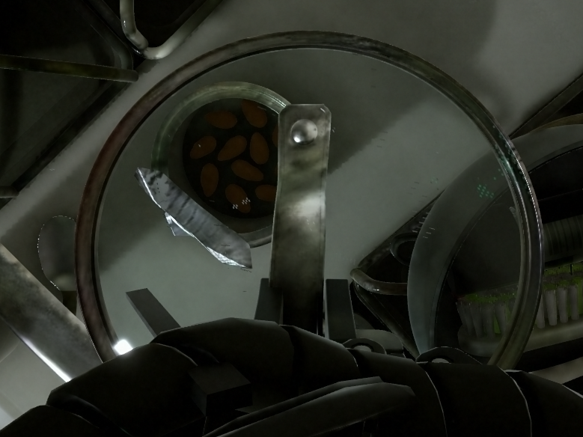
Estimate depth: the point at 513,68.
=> 38.0 cm.
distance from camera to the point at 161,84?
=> 21.5 cm.
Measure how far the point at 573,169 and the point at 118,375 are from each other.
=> 30.6 cm.
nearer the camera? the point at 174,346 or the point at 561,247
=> The point at 174,346.
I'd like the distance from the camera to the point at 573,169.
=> 33.4 cm.
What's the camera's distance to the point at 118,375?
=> 8.4 cm.
